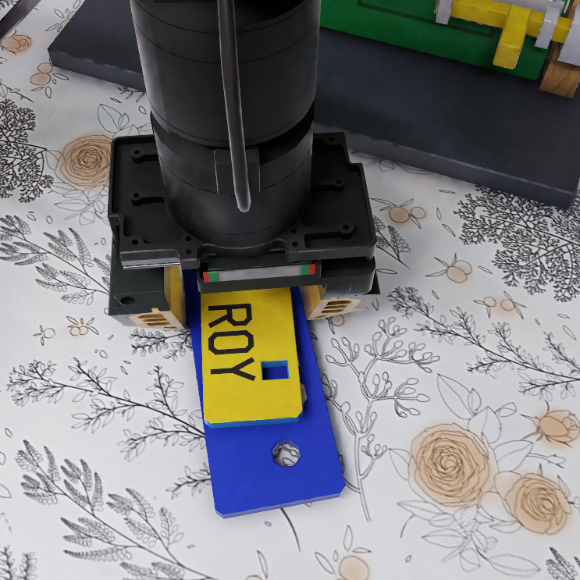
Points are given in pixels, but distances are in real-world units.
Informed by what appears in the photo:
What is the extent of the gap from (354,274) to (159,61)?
0.120 meters

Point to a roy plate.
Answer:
(243, 325)

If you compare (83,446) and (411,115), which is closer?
(83,446)

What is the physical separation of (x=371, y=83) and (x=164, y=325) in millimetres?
202

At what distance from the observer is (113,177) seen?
31.0 cm

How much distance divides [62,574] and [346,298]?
6.57 inches

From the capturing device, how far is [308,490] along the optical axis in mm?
343

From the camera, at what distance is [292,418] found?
0.354m

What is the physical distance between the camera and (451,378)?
1.247 feet

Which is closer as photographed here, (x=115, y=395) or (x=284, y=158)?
(x=284, y=158)

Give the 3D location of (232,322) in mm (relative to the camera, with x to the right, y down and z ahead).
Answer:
(-28, 15, 377)

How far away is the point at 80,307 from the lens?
0.396m

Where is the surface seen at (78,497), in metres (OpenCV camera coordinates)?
(-0.094, 0.092, 0.347)

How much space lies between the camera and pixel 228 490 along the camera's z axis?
0.342 metres

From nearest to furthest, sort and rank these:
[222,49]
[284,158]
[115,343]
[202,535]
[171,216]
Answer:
1. [222,49]
2. [284,158]
3. [171,216]
4. [202,535]
5. [115,343]

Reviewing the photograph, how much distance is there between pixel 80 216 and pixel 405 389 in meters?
0.200

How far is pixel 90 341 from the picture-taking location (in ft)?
1.268

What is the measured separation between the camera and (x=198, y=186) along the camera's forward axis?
26.3cm
